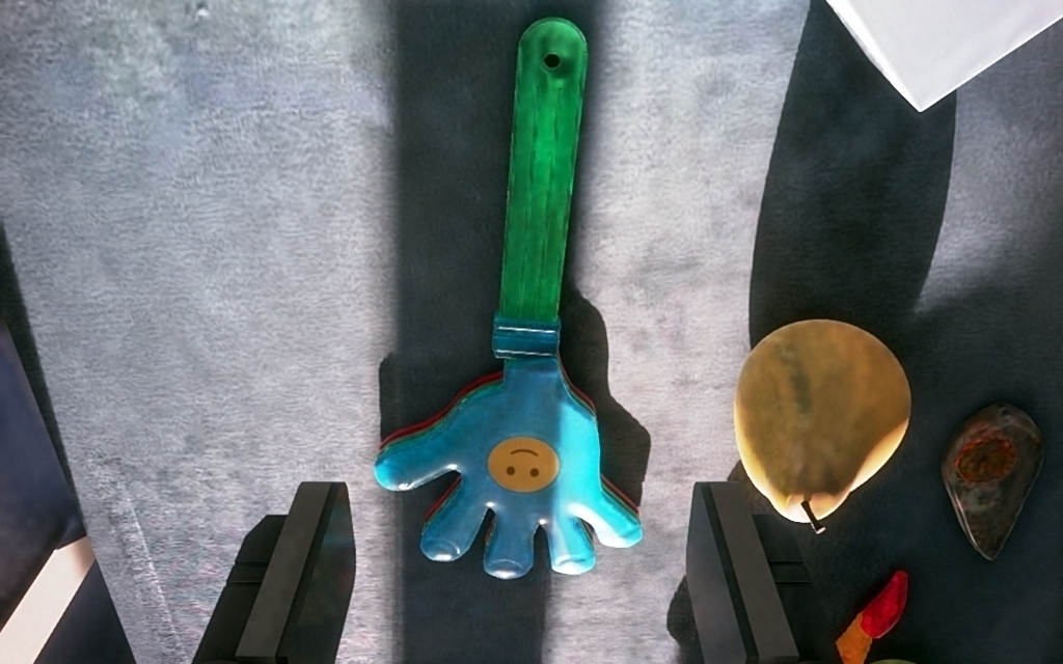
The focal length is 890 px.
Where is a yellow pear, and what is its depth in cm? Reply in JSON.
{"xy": [817, 403], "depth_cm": 33.6}
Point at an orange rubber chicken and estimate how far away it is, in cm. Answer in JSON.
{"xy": [881, 616], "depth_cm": 45.7}
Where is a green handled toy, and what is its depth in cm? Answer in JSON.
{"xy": [517, 451], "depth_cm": 40.2}
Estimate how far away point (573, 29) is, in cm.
31.6
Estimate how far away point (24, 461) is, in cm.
62.0
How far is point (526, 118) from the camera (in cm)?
33.2
